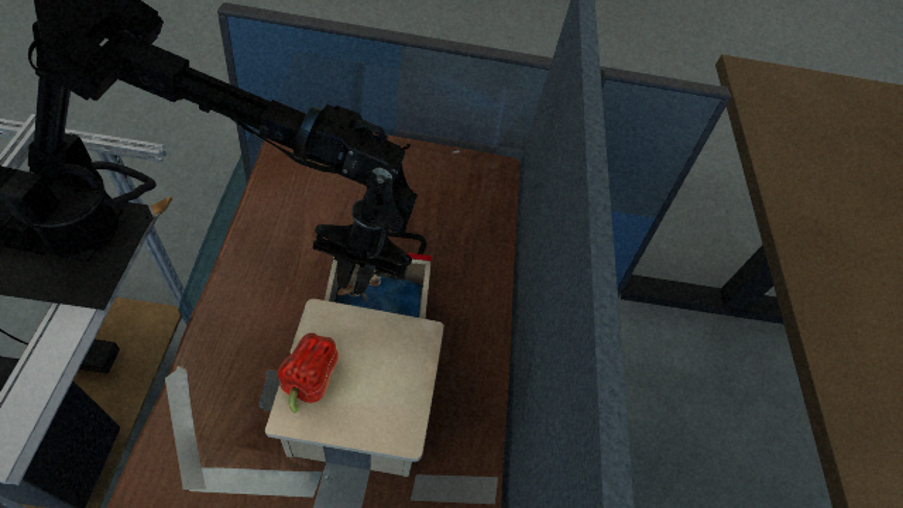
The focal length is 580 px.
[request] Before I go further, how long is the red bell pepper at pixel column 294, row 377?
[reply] 3 inches.
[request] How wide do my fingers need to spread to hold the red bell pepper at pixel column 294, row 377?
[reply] 2 inches.
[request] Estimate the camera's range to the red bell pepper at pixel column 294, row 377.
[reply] 21 inches.
